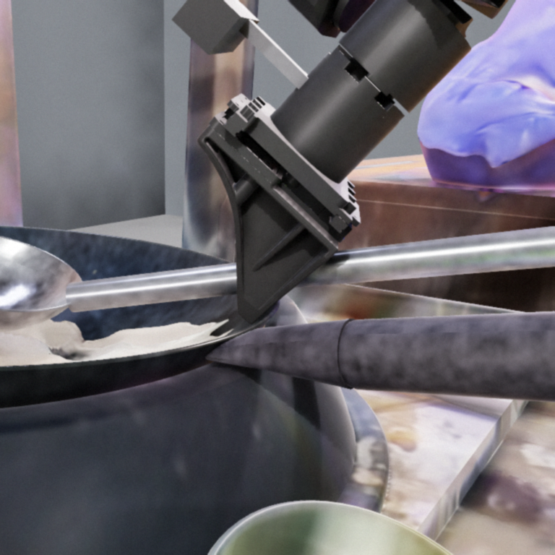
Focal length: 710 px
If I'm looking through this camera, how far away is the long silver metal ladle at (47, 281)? 51.0 cm
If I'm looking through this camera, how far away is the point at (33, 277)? 51.4 cm
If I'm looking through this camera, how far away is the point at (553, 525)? 44.0 cm
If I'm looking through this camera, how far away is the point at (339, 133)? 38.9 cm
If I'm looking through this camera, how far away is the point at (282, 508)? 21.4 cm
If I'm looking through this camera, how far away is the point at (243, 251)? 42.8 cm
